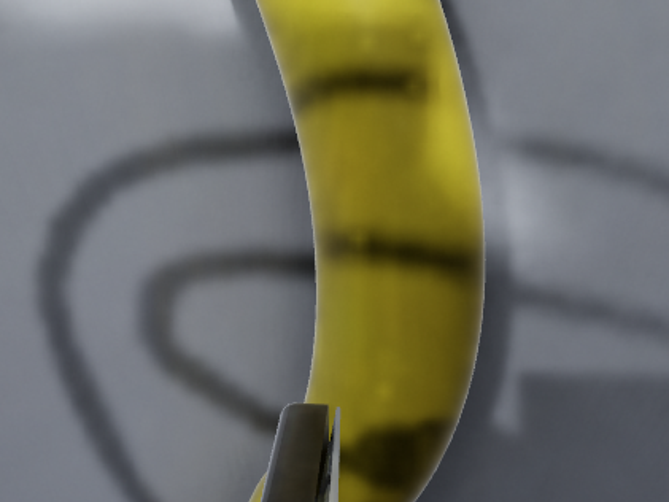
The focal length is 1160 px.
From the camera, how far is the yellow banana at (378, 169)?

220 millimetres.

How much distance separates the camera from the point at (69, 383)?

257 millimetres.

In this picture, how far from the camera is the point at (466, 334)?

238 millimetres.

